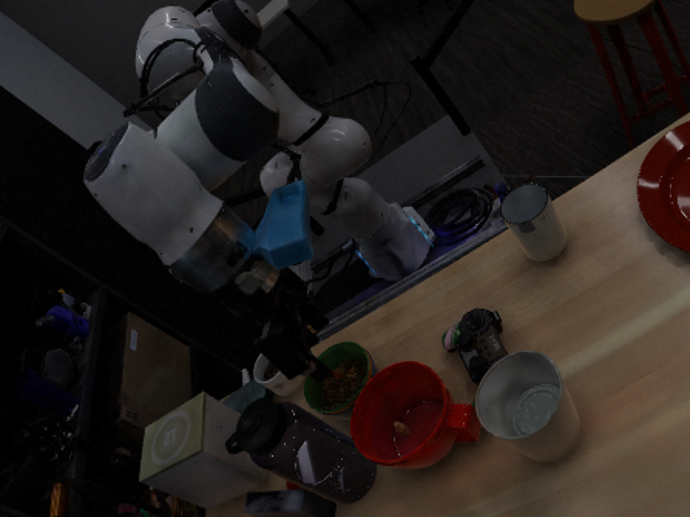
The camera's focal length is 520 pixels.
Query: What's the depth to the dark water bottle at 326,460 (cm)? No need to be exact.
Result: About 61cm.
Query: What's the depth to the red bowl at 403,392 (cm)? No need to be exact.
Result: About 71cm.
Query: What's the depth to the white cup at 527,371 (cm)? No need to be exact.
Result: About 56cm.
Query: What's the depth to the point at 88,284 (cm)? No need to be exact.
Result: About 152cm.
Query: What's the depth to the point at 189,79 (cm)? No need to be exact.
Result: About 66cm.
